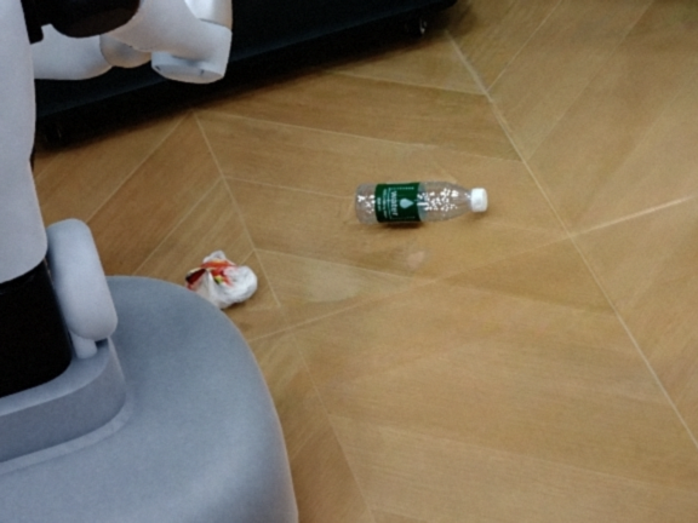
Query: What's the actual width across the clear plastic bottle located at (433, 194), in metres?
Result: The clear plastic bottle located at (433, 194) is approximately 0.06 m in width.
Query: What is the maximum extent of the clear plastic bottle located at (433, 194), in metres?
Result: The true length of the clear plastic bottle located at (433, 194), not its pixel size, is 0.16 m.
Query: distance camera the clear plastic bottle located at (433, 194)
Measure in metres.
Result: Measured from the camera, the clear plastic bottle located at (433, 194) is 3.98 m away.
